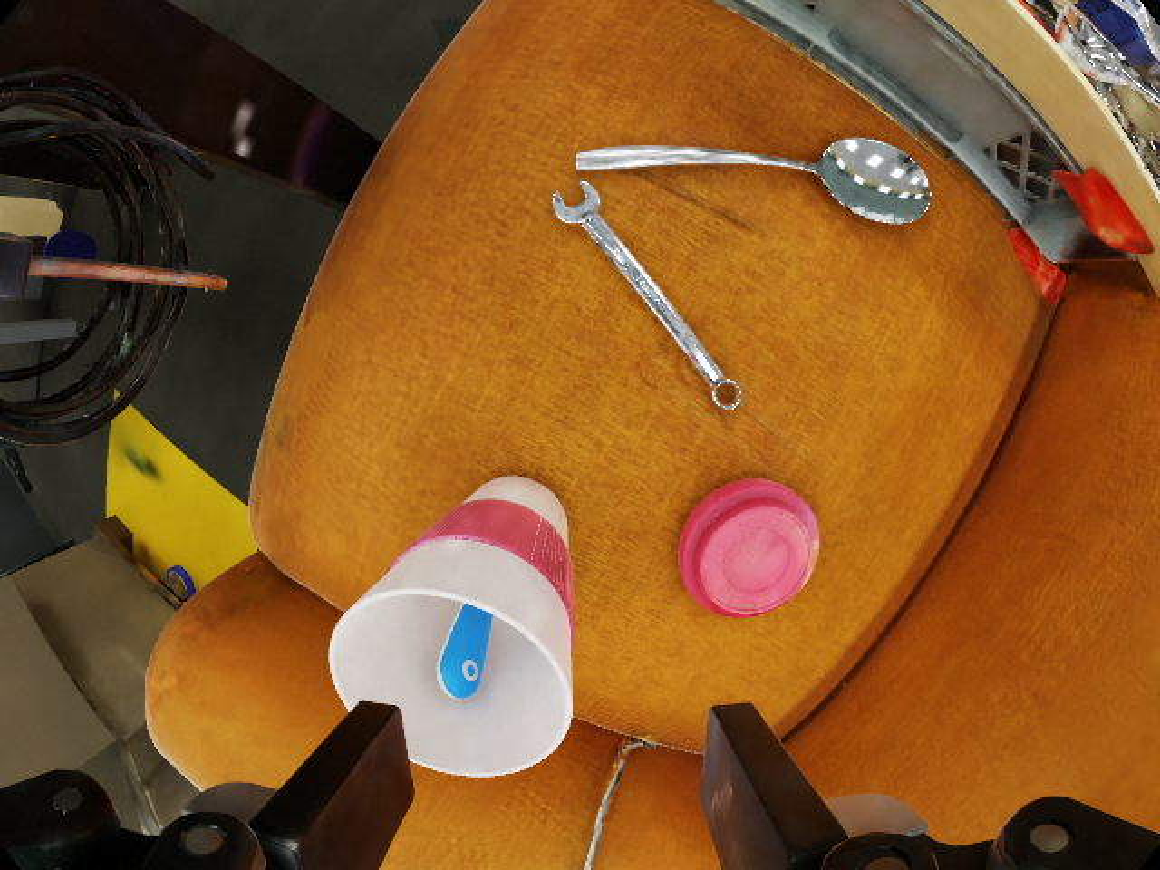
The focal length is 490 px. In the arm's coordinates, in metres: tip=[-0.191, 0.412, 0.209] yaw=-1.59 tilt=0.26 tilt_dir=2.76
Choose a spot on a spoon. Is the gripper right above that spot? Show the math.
Spoon: at (858, 183)
Spot straight below the gripper: (610, 447)
Offset right in the image ≈ 0.163 m
Offset up in the image ≈ 0.177 m
Image right, in the arm's axes = (cos(yaw), sin(yaw)) = (cos(-1.59), sin(-1.59)) = (-0.019, -1.000)
Image up, in the arm's axes = (-sin(yaw), cos(yaw)) = (1.000, -0.019)
Move = offset right × image right + offset up × image up = 0.163 × (-0.019, -1.000) + 0.177 × (1.000, -0.019) = (0.174, -0.166) m
New position = tip + move = (-0.191, 0.412) + (0.174, -0.166) = (-0.017, 0.246) m
Distance to move = √(0.174² + (-0.166)²) = 0.240 m
Lined up (within 0.02 m)? 0.240 ≥ 0.02, so no
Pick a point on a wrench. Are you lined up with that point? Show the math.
Wrench: at (638, 281)
Spot straight below the gripper: (610, 447)
Offset right in the image ≈ 0.016 m
Offset up in the image ≈ 0.101 m
Image right, in the arm's axes = (cos(yaw), sin(yaw)) = (cos(-1.59), sin(-1.59)) = (-0.019, -1.000)
Image up, in the arm's axes = (-sin(yaw), cos(yaw)) = (1.000, -0.019)
Move = offset right × image right + offset up × image up = 0.016 × (-0.019, -1.000) + 0.101 × (1.000, -0.019) = (0.101, -0.018) m
New position = tip + move = (-0.191, 0.412) + (0.101, -0.018) = (-0.090, 0.394) m
Distance to move = √(0.101² + (-0.018)²) = 0.103 m
Lined up (within 0.02 m)? 0.103 ≥ 0.02, so no
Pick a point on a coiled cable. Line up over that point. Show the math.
Coiled cable: at (164, 140)
Spot straight below the gripper: (610, 447)
Offset right in the image ≈ -0.207 m
Offset up in the image ≈ 0.178 m
Image right, in the arm's axes = (cos(yaw), sin(yaw)) = (cos(-1.59), sin(-1.59)) = (-0.019, -1.000)
Image up, in the arm's axes = (-sin(yaw), cos(yaw)) = (1.000, -0.019)
Move = offset right × image right + offset up × image up = -0.207 × (-0.019, -1.000) + 0.178 × (1.000, -0.019) = (0.182, 0.204) m
New position = tip + move = (-0.191, 0.412) + (0.182, 0.204) = (-0.009, 0.616) m
Distance to move = √(0.182² + 0.204²) = 0.273 m
Lined up to begin with (within 0.02 m)? 0.273 ≥ 0.02, so no
